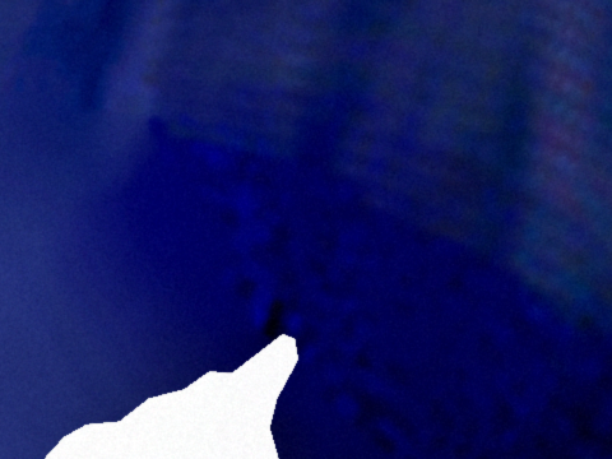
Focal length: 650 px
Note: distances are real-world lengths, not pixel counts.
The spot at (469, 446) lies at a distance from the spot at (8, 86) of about 17.7 centimeters.
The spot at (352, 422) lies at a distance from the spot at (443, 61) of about 10.2 centimeters.
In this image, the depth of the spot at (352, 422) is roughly 18.6 centimeters.
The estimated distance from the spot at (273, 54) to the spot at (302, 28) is 1.1 centimeters.
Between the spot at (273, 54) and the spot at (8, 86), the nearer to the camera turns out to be the spot at (273, 54).
